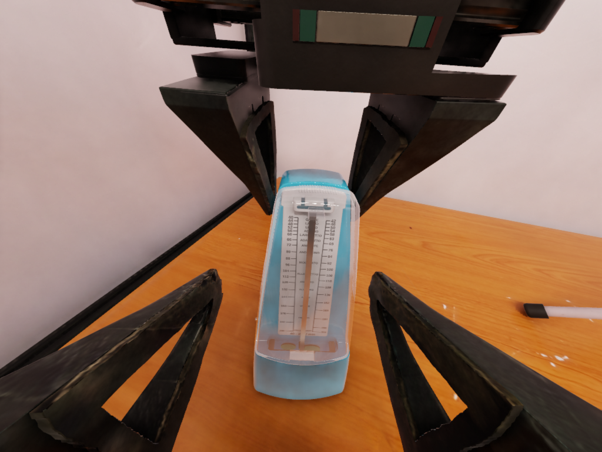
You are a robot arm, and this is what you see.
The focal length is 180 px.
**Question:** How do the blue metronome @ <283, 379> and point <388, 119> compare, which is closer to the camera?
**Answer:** point <388, 119>

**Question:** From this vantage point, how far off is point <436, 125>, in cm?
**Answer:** about 5.5 centimetres

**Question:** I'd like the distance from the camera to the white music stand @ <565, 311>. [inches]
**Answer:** about 8.9 inches

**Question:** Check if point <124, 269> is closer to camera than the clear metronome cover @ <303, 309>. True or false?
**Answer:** false

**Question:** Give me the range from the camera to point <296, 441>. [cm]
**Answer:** about 15.1 centimetres

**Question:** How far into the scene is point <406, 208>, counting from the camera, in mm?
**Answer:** about 486 millimetres

